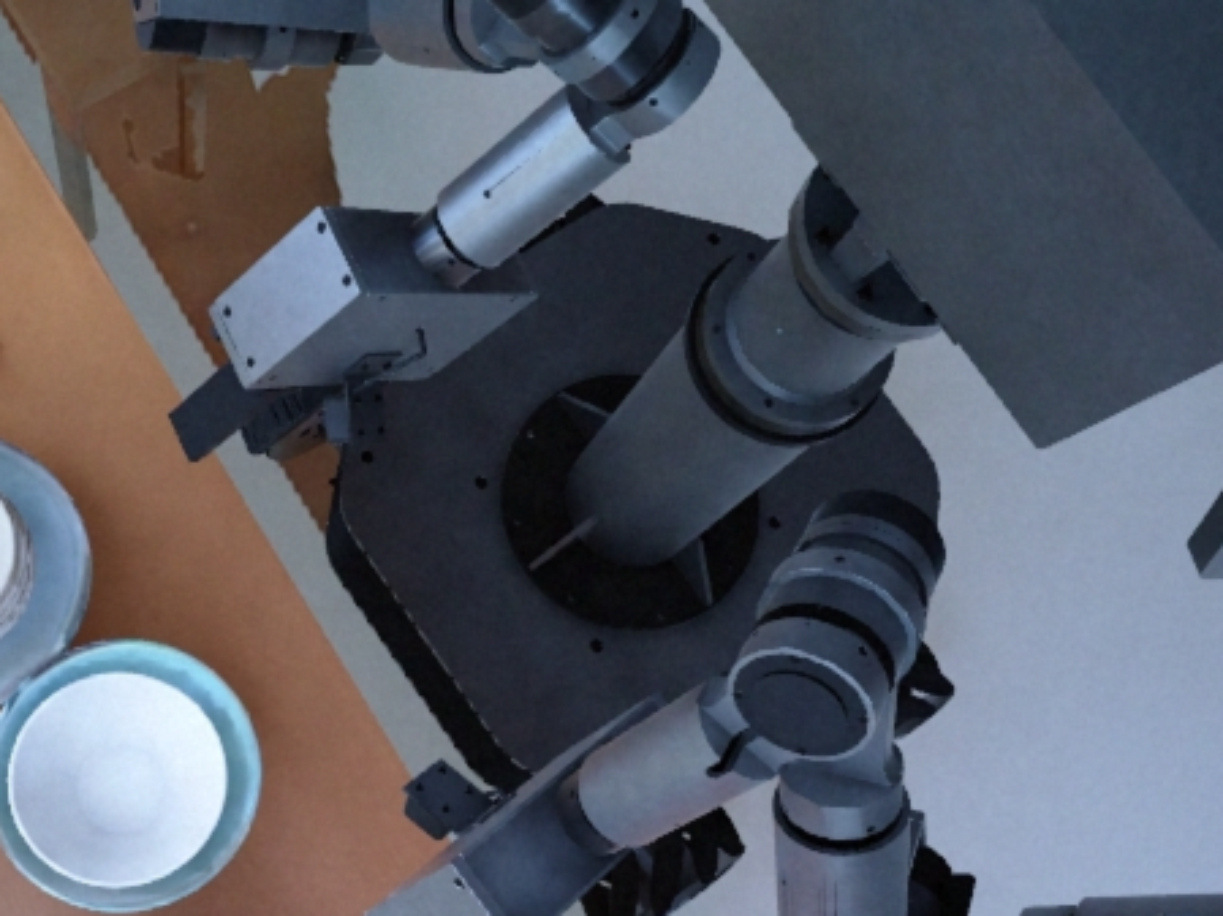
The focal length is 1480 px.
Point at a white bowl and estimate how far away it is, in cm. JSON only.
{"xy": [126, 795], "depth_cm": 85.8}
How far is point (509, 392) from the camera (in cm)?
141.0
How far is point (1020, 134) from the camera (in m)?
0.537
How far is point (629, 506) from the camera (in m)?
1.252
